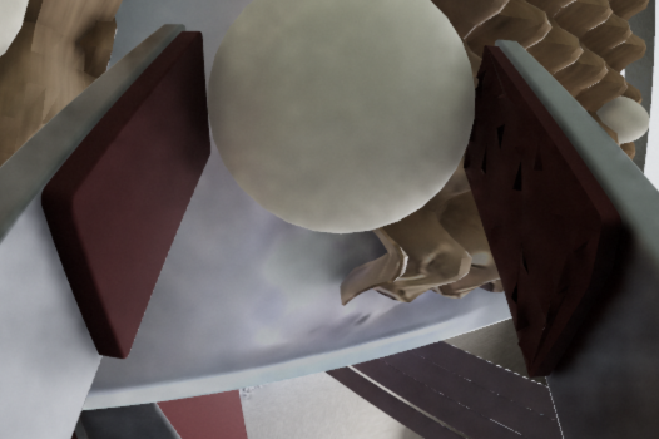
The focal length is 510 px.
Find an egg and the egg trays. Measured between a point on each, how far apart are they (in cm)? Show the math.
Egg: pixel (365, 107), depth ≈ 5.9 cm
Egg trays: pixel (99, 42), depth ≈ 13.9 cm
Offset across the image ≈ 7.9 cm
Depth offset = 13.9 - 5.9 = 8.0 cm
Straight-line distance = √(offset across the image² + depth offset²) = √(7.9² + 8.0²) = 11.2 cm
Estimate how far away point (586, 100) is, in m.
0.398
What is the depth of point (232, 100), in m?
0.065
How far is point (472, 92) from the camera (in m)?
0.071
